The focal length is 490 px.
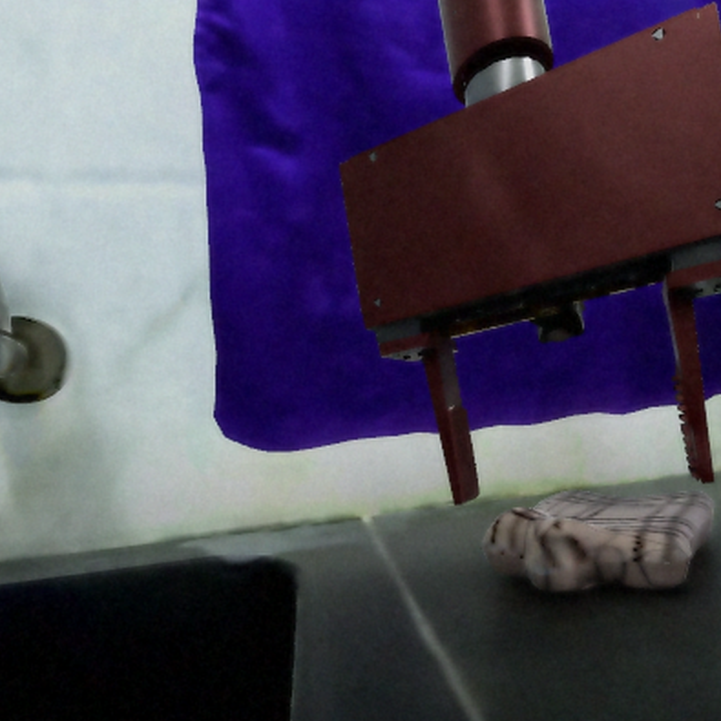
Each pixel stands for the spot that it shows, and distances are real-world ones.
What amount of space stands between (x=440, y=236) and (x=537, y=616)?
6.83 inches

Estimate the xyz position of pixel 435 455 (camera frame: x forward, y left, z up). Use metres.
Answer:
(0.457, -0.075, -0.092)

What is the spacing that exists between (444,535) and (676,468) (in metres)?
0.30

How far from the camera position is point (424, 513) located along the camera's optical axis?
0.43 m

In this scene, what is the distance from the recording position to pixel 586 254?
187 millimetres

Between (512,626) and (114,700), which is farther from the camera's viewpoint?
(114,700)

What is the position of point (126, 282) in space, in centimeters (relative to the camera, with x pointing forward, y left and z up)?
(45.2, 18.9, 6.2)

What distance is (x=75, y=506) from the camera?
16.85 inches

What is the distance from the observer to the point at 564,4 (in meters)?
0.50

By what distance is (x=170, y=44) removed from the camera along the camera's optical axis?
18.82 inches

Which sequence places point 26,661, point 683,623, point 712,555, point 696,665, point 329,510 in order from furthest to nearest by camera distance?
1. point 329,510
2. point 26,661
3. point 712,555
4. point 683,623
5. point 696,665

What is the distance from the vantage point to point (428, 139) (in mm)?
227

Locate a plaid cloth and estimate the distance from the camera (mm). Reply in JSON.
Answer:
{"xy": [645, 552], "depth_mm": 209}

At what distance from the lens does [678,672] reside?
0.476 feet

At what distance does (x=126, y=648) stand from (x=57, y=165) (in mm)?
382

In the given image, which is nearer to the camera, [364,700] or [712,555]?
[364,700]

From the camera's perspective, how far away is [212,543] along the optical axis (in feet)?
1.33

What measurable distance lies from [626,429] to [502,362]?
6.13 inches
